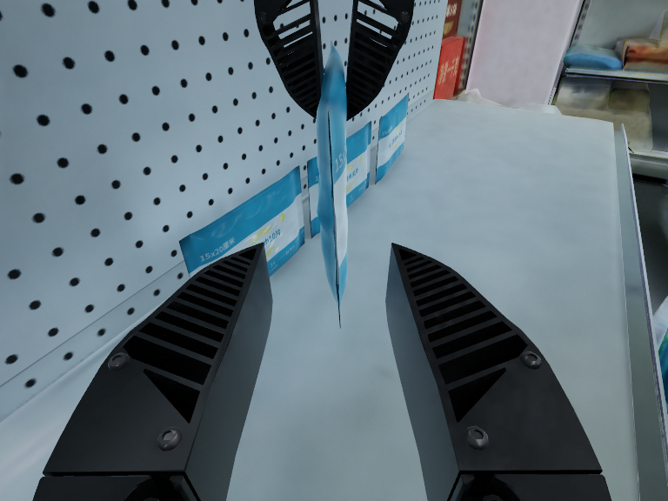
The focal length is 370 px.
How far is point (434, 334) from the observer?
0.081 metres

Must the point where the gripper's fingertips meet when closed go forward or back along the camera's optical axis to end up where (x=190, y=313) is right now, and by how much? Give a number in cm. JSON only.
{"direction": "back", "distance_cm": 2.8}

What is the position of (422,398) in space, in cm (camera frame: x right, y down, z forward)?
(1.9, 3.2, 8.0)

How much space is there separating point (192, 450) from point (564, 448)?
0.197 ft

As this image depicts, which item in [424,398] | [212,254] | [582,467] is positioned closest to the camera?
[582,467]

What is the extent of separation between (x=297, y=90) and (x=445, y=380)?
0.136 meters

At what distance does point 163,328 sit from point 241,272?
2.3 centimetres

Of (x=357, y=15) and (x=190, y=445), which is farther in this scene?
(x=357, y=15)

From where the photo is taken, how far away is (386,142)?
1.528 ft

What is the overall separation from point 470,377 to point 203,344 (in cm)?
5.4

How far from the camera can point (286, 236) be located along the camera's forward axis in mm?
333

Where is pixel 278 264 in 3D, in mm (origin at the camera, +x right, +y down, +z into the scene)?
(-50, 13, 337)

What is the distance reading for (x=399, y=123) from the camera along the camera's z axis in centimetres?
50.2

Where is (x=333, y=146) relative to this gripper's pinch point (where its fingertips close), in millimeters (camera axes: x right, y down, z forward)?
(2, -40, 2)

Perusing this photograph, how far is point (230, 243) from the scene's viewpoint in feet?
0.885

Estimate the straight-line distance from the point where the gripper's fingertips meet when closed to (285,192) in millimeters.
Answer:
209

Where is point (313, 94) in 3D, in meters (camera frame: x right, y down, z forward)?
(-0.009, -0.070, 0.168)

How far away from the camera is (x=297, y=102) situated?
6.47 inches

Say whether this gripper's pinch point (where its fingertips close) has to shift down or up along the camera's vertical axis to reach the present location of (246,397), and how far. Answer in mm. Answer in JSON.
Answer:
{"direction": "down", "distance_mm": 29}

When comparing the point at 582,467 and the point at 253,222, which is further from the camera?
the point at 253,222

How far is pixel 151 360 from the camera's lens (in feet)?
0.272

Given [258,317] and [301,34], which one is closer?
[258,317]

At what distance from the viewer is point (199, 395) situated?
68 millimetres

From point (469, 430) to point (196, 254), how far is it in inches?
8.76

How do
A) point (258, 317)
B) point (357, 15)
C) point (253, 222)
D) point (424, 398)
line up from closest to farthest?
point (424, 398)
point (258, 317)
point (357, 15)
point (253, 222)

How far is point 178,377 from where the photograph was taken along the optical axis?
0.071m
